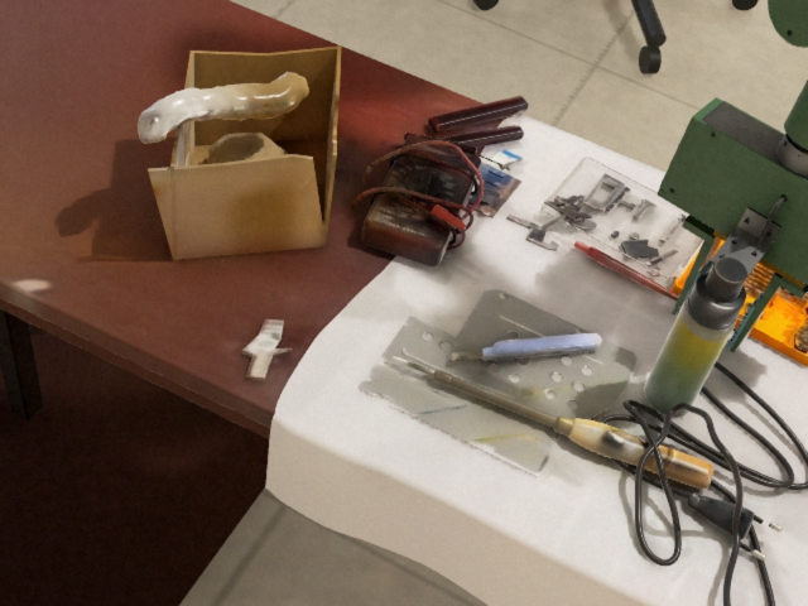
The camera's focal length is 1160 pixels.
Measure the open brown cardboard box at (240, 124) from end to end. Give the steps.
Physical size ≈ 16.0 cm
Opposite edges: (238, 52), (245, 253)
Size in pixels = √((245 − 238)² + (253 − 52)²) = 201 px
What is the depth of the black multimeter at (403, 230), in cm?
91.7
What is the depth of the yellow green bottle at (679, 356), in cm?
78.8
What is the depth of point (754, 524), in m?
0.805
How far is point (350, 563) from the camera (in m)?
1.569
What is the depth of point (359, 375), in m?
0.844
